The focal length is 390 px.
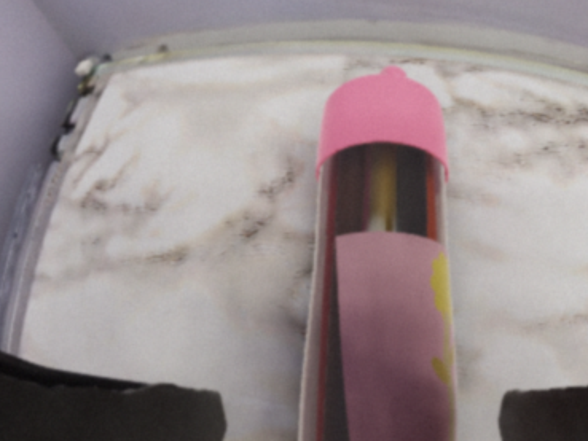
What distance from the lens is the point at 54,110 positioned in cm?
23.8

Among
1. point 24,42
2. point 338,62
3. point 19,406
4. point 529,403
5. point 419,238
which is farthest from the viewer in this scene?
point 24,42

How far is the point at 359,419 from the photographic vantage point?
77mm

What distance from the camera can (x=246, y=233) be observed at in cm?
14.9

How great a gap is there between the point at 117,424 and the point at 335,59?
174 millimetres

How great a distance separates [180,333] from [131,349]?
23 mm

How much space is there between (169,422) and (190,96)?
0.519 ft

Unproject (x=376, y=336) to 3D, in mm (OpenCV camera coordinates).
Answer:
(18, 26, 84)

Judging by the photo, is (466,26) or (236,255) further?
(466,26)

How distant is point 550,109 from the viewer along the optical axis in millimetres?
149

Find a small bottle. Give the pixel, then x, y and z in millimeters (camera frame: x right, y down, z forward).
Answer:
(378,204), at (21, -4, 98)

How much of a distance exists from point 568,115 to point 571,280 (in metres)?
0.082

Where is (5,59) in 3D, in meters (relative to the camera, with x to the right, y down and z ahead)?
(-0.183, -0.104, 0.188)

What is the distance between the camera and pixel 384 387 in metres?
0.078

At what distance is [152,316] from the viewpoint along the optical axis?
0.143 meters

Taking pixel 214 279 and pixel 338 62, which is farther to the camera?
pixel 338 62

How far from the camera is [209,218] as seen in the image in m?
0.155

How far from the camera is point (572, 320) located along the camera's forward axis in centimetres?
11.1
